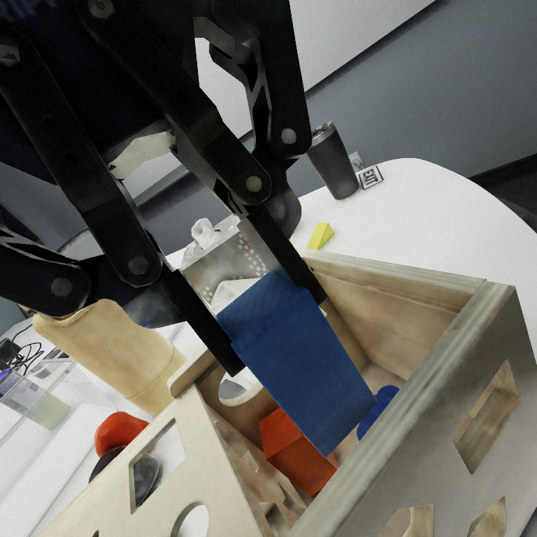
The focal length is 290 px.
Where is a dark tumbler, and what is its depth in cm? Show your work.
Position in the image: (328, 159)
Edge pixels: (318, 135), (348, 196)
Span in the image = sqrt((348 - 318)**2 + (196 - 135)**2) = 68 px
Real span ~ 13.7 cm
Depth = focal length * real span / span in the image = 290 * 13.7 / 68 = 58.4 cm
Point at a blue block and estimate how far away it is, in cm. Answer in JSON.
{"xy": [311, 381], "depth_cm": 9.9}
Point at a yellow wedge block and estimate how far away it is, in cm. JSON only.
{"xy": [321, 238], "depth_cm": 51.3}
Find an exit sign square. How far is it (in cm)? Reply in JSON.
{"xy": [370, 181], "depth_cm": 60.7}
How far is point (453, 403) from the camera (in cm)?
10.2
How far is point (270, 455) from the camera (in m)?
0.190
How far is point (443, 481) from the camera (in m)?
0.108
